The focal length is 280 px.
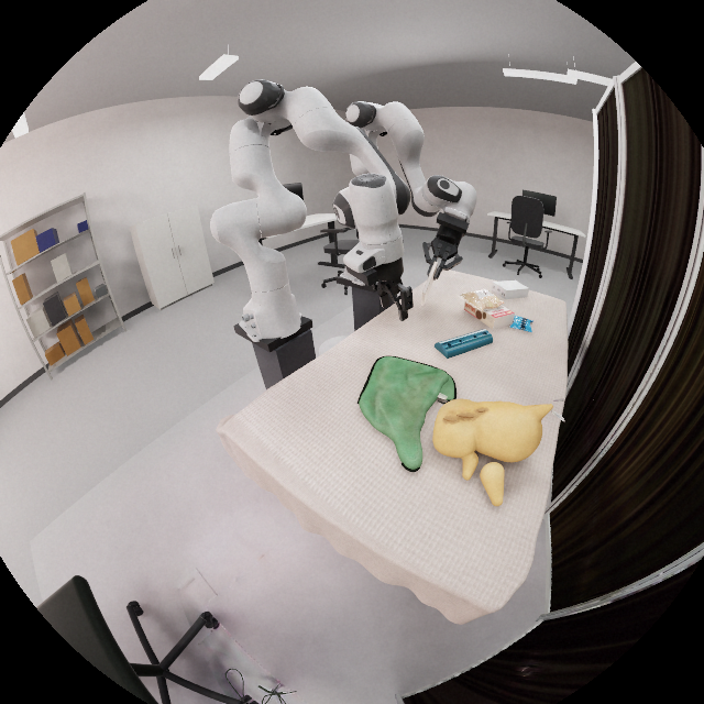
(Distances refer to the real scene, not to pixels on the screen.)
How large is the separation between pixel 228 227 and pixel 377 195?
373 mm

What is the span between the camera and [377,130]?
2.569 feet

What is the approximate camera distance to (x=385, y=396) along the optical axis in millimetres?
565

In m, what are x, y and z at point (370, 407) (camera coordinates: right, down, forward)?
(0.036, 0.110, 0.546)

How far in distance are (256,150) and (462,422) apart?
75.7 centimetres

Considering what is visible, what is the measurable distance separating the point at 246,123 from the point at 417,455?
0.852m

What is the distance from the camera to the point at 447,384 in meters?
0.593

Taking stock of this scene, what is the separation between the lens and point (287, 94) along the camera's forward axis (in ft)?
1.505

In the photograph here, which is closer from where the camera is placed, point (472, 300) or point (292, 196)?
point (292, 196)

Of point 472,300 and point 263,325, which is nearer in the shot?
point 263,325

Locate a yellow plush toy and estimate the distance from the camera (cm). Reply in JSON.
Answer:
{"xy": [468, 422], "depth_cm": 42.0}

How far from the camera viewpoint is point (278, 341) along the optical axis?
774 millimetres

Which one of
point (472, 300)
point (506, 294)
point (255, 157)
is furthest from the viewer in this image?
point (506, 294)

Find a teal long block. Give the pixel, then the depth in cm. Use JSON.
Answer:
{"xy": [449, 351], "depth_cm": 68.0}

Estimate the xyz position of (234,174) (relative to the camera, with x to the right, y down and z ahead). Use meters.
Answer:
(-0.296, -0.448, 0.566)

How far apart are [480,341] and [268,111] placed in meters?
0.815

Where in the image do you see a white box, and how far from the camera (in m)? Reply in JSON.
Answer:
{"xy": [510, 287], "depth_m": 0.972}

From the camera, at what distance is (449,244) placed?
749 millimetres

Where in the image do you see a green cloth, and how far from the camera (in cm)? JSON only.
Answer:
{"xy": [397, 385], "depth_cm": 59.1}

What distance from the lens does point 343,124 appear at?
0.495 meters

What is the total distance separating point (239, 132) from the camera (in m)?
0.519
